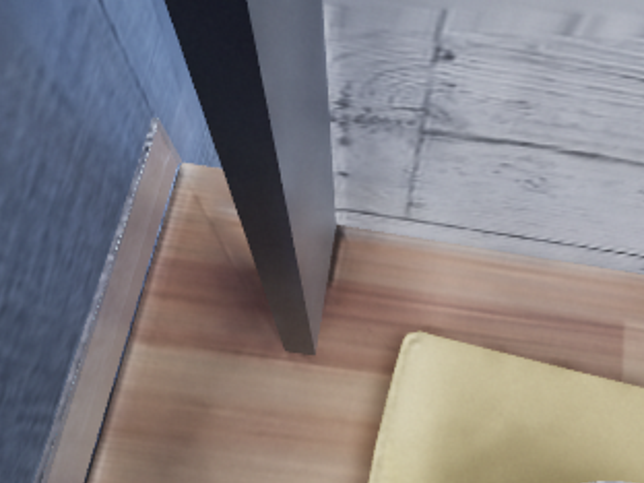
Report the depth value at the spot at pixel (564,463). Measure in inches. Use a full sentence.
The distance from the camera to the spot at pixel (564,463) is 6.3 in.

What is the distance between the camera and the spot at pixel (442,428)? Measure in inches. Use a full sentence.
Along the camera's viewing axis, the spot at pixel (442,428) is 6.6 in out.

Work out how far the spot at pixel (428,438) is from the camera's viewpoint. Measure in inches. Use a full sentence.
The spot at pixel (428,438) is at a depth of 6.6 in.

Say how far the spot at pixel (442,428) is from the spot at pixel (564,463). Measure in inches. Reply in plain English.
Straight-line distance, the spot at pixel (442,428) to the spot at pixel (564,463): 1.6 in.

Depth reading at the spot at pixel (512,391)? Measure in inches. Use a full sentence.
The distance between the lens and the spot at pixel (512,391) is 6.7 in.

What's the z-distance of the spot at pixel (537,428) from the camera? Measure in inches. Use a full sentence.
The distance between the camera and the spot at pixel (537,428) comes out to 6.5 in.

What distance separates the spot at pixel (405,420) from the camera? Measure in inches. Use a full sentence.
In this image, the depth of the spot at pixel (405,420) is roughly 6.7 in.

